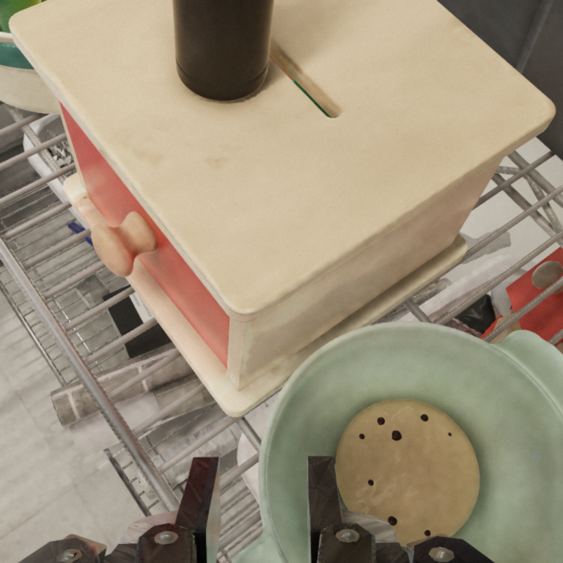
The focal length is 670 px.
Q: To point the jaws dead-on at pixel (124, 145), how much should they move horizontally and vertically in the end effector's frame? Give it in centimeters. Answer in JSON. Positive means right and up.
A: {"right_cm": -4.8, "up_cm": 9.4}
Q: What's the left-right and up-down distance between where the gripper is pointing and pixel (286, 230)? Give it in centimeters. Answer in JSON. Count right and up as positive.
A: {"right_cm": 0.6, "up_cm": 6.7}
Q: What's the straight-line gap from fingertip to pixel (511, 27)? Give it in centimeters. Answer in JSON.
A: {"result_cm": 29.0}
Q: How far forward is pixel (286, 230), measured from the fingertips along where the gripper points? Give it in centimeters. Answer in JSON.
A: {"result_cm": 4.3}
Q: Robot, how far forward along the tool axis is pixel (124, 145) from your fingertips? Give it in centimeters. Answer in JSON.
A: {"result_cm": 5.8}
